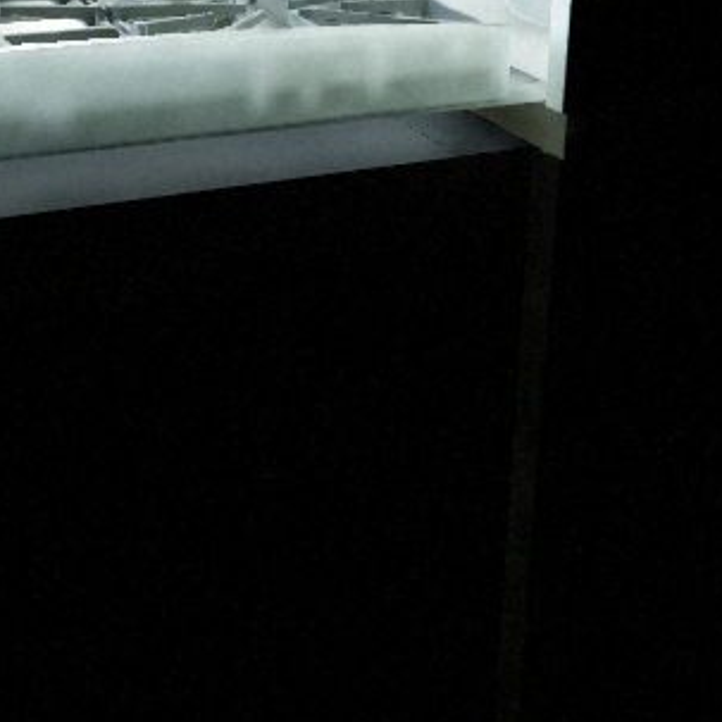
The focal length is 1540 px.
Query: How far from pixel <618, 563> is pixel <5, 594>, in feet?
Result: Approximately 1.8 ft
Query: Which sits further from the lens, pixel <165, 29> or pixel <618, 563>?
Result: Pixel <618, 563>
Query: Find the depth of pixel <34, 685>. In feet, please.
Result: Approximately 3.9 ft
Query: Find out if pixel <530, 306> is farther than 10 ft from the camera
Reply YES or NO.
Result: NO
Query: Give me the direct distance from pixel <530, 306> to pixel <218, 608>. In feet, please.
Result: Approximately 1.1 ft
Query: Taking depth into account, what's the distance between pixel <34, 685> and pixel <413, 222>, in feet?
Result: Approximately 1.5 ft
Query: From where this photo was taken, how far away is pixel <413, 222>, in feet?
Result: Approximately 3.9 ft
